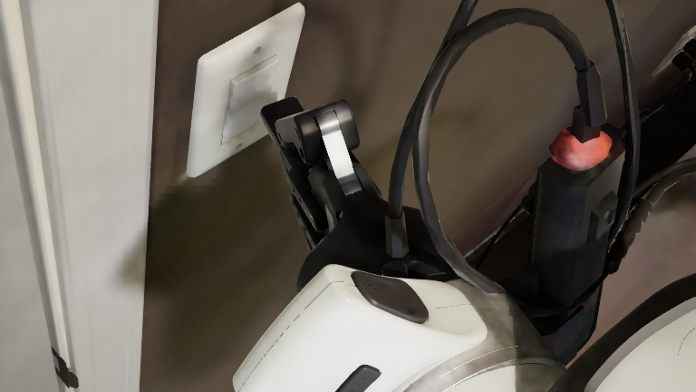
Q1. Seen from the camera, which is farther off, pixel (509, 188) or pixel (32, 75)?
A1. pixel (509, 188)

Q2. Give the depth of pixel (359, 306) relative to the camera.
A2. 32.6 cm.

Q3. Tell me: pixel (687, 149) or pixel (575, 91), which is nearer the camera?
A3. Pixel (575, 91).

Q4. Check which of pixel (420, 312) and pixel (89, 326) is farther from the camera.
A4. Pixel (89, 326) is farther.

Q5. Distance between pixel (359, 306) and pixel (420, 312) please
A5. approx 2.9 cm

